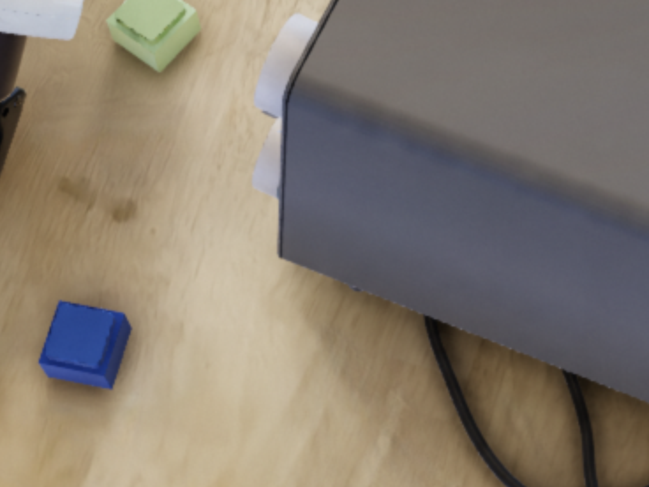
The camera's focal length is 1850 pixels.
the spot at pixel (150, 330) depth (from camera) - 895 mm
distance from camera to the light green toy brick near (168, 27) - 934 mm
depth to the blue toy brick near (83, 344) - 869 mm
the spot at pixel (122, 454) depth estimate - 872 mm
distance camera to the spot at pixel (159, 311) - 899 mm
